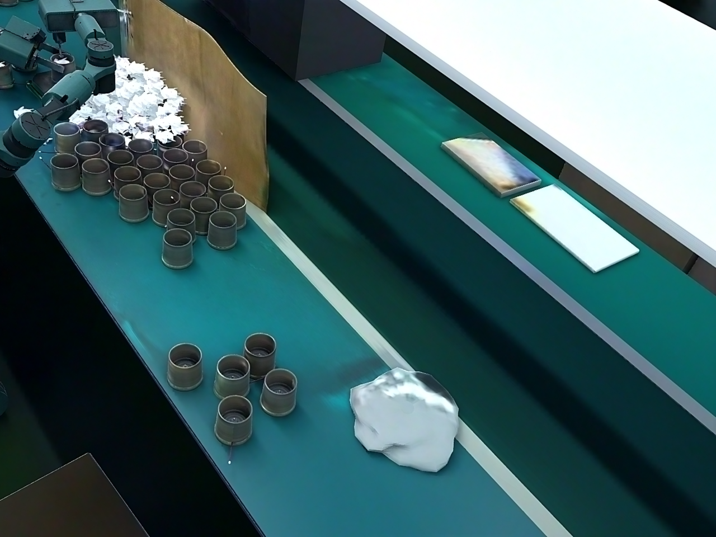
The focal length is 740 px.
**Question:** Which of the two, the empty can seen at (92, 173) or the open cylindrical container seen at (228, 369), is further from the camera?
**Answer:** the empty can

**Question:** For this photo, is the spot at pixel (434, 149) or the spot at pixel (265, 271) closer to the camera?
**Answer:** the spot at pixel (265, 271)

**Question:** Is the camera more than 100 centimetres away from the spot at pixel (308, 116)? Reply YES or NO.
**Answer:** YES

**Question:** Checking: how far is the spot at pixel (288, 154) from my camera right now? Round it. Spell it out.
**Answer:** one hundred ninety centimetres

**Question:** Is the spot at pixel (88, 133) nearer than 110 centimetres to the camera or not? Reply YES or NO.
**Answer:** NO

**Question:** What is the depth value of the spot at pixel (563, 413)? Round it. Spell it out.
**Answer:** one hundred forty-two centimetres

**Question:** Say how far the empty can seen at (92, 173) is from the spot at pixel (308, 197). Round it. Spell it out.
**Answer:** forty-nine centimetres

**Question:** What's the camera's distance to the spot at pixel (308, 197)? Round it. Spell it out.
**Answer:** one hundred seventy-eight centimetres

